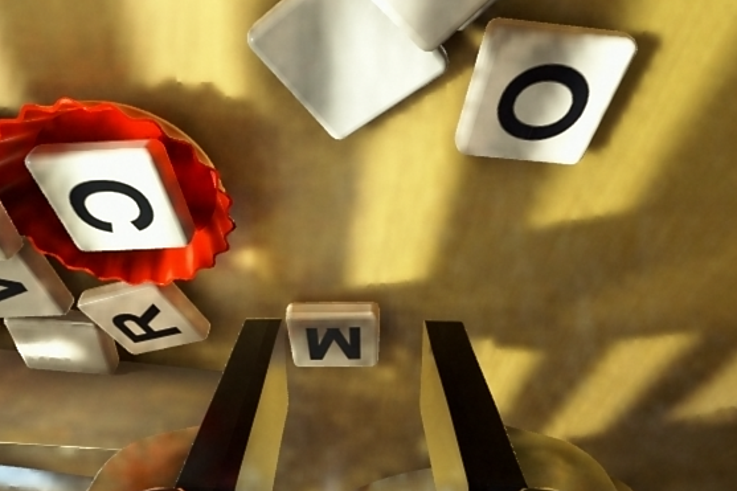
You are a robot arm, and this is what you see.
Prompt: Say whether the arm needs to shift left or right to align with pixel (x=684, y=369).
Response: right

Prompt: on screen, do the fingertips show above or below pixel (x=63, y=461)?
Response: above

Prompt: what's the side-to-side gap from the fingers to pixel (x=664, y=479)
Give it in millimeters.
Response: right by 105 millimeters

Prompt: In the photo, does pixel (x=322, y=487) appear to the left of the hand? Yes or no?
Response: yes

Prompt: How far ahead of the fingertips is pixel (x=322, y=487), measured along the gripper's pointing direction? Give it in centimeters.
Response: around 4.4 centimeters

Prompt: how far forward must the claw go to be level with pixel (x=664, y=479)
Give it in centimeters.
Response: around 4.3 centimeters

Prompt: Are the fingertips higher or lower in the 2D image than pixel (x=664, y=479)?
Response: higher

